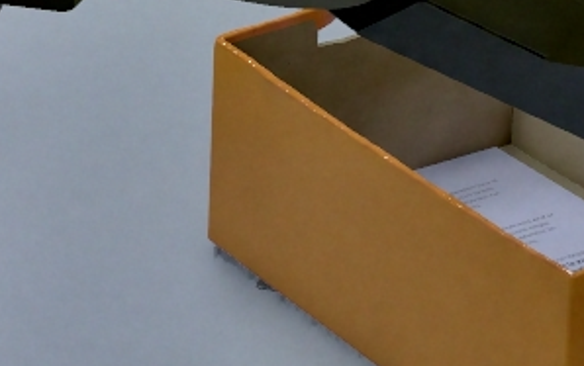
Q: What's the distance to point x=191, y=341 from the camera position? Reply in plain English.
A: Point x=191, y=341 appears at a camera distance of 2.33 meters.
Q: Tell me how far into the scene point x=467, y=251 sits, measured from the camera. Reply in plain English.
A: The z-distance from the camera to point x=467, y=251 is 2.17 meters.
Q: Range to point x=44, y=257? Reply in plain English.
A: The range from the camera to point x=44, y=257 is 2.44 meters.
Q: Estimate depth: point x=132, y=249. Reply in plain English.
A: Relative to the camera, point x=132, y=249 sits at a depth of 2.45 meters.
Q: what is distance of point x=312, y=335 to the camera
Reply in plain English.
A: From the lens, point x=312, y=335 is about 2.34 meters away.
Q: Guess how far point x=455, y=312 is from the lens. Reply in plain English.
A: From the lens, point x=455, y=312 is about 2.20 meters away.
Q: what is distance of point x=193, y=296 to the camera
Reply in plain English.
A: From the viewpoint of this photo, point x=193, y=296 is 2.39 meters away.
